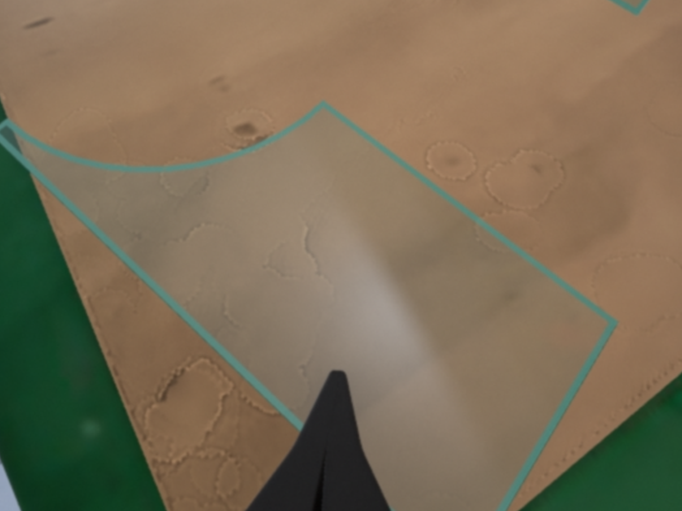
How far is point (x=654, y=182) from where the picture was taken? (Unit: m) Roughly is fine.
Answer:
Approximately 0.13 m
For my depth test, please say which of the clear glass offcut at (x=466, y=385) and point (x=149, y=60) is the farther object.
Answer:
Point (x=149, y=60)
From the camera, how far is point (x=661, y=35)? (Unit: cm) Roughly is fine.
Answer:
Approximately 14 cm
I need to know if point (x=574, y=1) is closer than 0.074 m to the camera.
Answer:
Nope
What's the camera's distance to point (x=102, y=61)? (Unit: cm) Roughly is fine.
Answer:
Approximately 15 cm
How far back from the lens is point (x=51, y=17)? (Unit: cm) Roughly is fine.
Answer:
Approximately 16 cm
